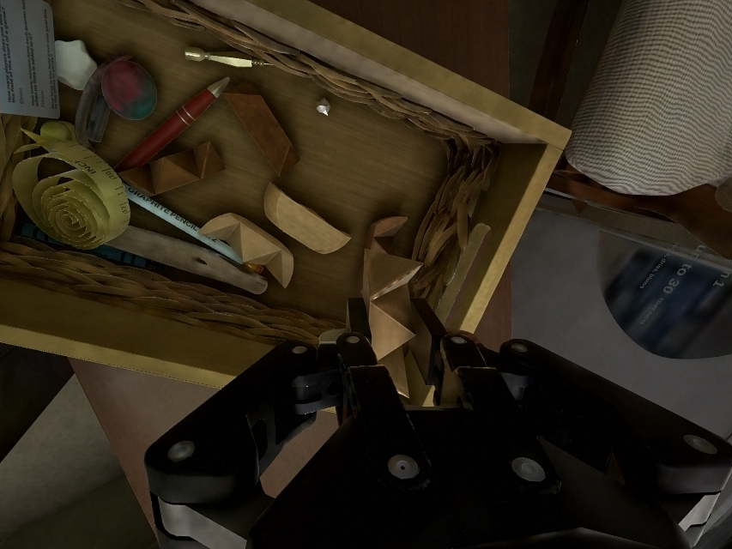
(1) the curved grey strip near 97,80 vs the quiz card near 6,83, which is further away
Solution: Comparing the curved grey strip near 97,80 with the quiz card near 6,83, the object at greater depth is the curved grey strip.
(2) Q: distance between the quiz card near 6,83 and the curved grey strip near 97,80?
Solution: The straight-line distance between the quiz card near 6,83 and the curved grey strip near 97,80 is 57 mm.
(3) How far from the camera would you say the spot at 206,268 is?
Solution: The estimated depth of the spot at 206,268 from the camera is 278 mm.
(4) Has the yellow tape measure near 90,202 got more than 330 mm of space between it and the camera?
Solution: No
(5) What's the camera depth reading for the spot at 400,530?
Solution: From the viewpoint of this photo, the spot at 400,530 is 69 mm away.
(6) What's the camera depth reading for the driftwood stick near 180,253?
Solution: The driftwood stick near 180,253 lies at roughly 271 mm from the camera.
